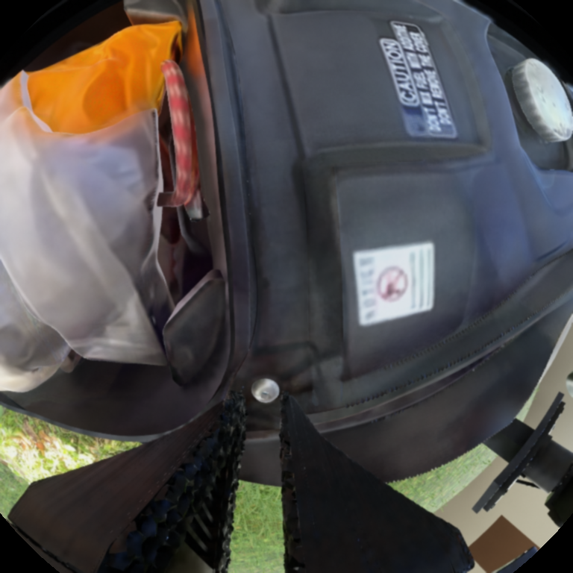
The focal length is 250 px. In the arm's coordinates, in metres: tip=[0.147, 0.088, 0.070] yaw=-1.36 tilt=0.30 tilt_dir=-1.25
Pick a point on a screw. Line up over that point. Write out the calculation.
Screw: at (264, 395)
Going straight down, the gripper lands at: (259, 398)
Offset right in the picture ≈ 0.002 m
Offset up in the picture ≈ 0.000 m
Picture right, in the arm's axes = (cos(yaw), sin(yaw)) = (cos(-1.36), sin(-1.36)) = (0.209, -0.978)
Picture up, in the arm's axes = (-sin(yaw), cos(yaw)) = (0.978, 0.209)
Move = offset right × picture right + offset up × picture up = 0.002 × (0.209, -0.978) + 0.000 × (0.978, 0.209) = (0.000, -0.002) m
Goal = tip + move = (0.147, 0.088) + (0.000, -0.002) = (0.147, 0.086) m
Distance to move = √(0.000² + (-0.002)²) = 0.002 m
Lined up before the move (within 0.02 m)? 0.002 < 0.02, so yes
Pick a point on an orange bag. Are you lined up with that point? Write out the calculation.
Orange bag: at (92, 80)
Going straight down, the gripper lands at: (259, 398)
Offset right in the picture ≈ -0.086 m
Offset up in the picture ≈ 0.154 m
Picture right, in the arm's axes = (cos(yaw), sin(yaw)) = (cos(-1.36), sin(-1.36)) = (0.209, -0.978)
Picture up, in the arm's axes = (-sin(yaw), cos(yaw)) = (0.978, 0.209)
Move = offset right × picture right + offset up × picture up = -0.086 × (0.209, -0.978) + 0.154 × (0.978, 0.209) = (0.133, 0.116) m
Goal = tip + move = (0.147, 0.088) + (0.133, 0.116) = (0.280, 0.204) m
Distance to move = √(0.133² + 0.116²) = 0.176 m
Lined up (within 0.02 m)? 0.176 ≥ 0.02, so no
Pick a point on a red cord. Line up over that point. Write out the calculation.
Red cord: at (186, 139)
Going straight down, the gripper lands at: (259, 398)
Offset right in the picture ≈ -0.029 m
Offset up in the picture ≈ 0.117 m
Picture right, in the arm's axes = (cos(yaw), sin(yaw)) = (cos(-1.36), sin(-1.36)) = (0.209, -0.978)
Picture up, in the arm's axes = (-sin(yaw), cos(yaw)) = (0.978, 0.209)
Move = offset right × picture right + offset up × picture up = -0.029 × (0.209, -0.978) + 0.117 × (0.978, 0.209) = (0.108, 0.053) m
Goal = tip + move = (0.147, 0.088) + (0.108, 0.053) = (0.255, 0.141) m
Distance to move = √(0.108² + 0.053²) = 0.120 m
Lined up before the move (within 0.02 m)? 0.120 ≥ 0.02, so no
